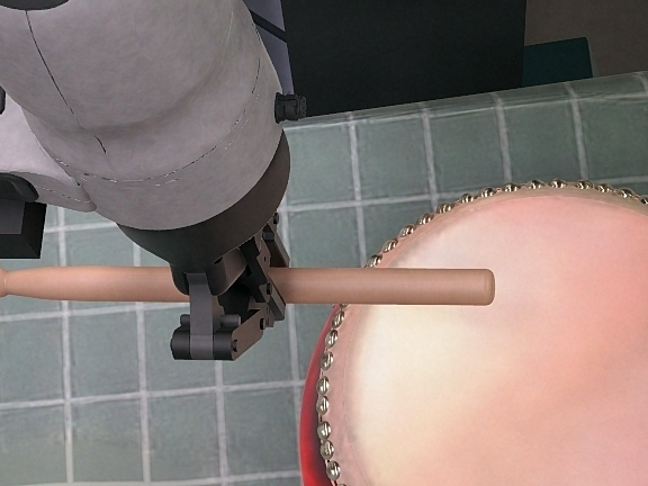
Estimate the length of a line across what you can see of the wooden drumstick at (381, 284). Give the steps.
Physical span ≈ 1.6 cm
Edges: (381, 304), (382, 268)
Span in the image = sqrt((382 - 381)^2 + (304 - 268)^2) = 36 px
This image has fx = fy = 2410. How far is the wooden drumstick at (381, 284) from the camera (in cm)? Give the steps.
Distance from the camera = focal length * physical span / span in the image = 2410 * 1.6 / 36 = 107.1 cm
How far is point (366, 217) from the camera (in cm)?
126.0
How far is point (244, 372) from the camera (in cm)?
123.4
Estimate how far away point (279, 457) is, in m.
1.22
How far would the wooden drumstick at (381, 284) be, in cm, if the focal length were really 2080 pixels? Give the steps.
Distance from the camera = focal length * physical span / span in the image = 2080 * 1.6 / 36 = 92.4 cm
